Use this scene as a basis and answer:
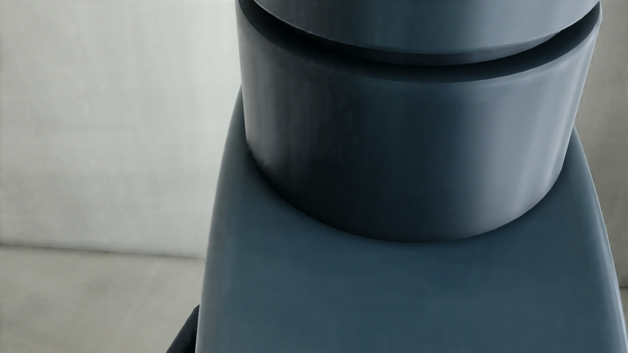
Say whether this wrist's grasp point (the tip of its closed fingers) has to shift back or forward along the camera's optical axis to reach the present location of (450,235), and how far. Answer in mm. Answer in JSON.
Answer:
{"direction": "back", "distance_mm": 51}

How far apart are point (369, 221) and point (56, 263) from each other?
0.671ft

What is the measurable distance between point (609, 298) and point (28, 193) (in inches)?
8.46

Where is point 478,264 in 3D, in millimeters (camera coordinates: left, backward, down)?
(-14, -64, 7)

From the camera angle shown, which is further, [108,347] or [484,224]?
[108,347]

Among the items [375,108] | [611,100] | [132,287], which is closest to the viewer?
[375,108]

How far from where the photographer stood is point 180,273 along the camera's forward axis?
245mm

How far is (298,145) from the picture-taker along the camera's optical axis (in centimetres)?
6.3

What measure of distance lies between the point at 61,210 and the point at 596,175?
6.64 inches

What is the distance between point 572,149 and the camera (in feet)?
0.243

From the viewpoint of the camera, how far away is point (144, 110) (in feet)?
0.729

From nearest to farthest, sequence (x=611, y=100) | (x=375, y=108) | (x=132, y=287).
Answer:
(x=375, y=108) < (x=611, y=100) < (x=132, y=287)

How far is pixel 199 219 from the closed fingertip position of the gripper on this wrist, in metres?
0.136

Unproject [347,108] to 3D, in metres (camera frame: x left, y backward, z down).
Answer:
(-0.003, -0.058, -0.005)

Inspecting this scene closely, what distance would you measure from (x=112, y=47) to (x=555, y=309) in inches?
6.92

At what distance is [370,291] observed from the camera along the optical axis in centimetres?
6.2

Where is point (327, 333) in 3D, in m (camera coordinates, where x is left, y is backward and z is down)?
(-0.001, -0.059, 0.012)

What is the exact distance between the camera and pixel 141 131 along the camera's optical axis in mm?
226

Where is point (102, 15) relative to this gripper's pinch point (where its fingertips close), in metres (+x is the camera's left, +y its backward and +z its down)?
(0.068, -0.090, -0.067)

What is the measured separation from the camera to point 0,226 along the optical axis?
0.820ft

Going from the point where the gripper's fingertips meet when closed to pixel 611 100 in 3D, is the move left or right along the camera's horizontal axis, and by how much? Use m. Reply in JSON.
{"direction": "right", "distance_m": 0.073}

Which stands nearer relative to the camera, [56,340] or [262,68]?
[262,68]

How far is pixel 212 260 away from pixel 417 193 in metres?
0.019

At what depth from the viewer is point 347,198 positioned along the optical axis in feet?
0.209

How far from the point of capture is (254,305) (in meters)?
0.061
